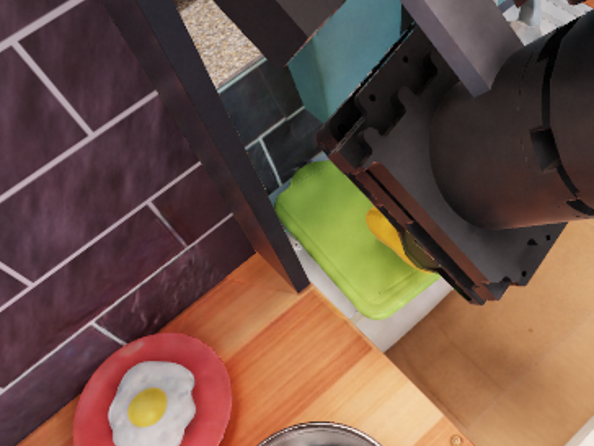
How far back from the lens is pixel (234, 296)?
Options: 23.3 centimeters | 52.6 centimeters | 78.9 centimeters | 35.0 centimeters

35.0 centimeters

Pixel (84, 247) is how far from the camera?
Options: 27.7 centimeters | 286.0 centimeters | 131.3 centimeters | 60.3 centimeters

27.7 centimeters

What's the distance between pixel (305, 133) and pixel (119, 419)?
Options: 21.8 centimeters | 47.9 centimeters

21.8 centimeters

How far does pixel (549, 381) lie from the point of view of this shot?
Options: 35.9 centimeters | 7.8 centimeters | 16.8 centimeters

35.9 centimeters

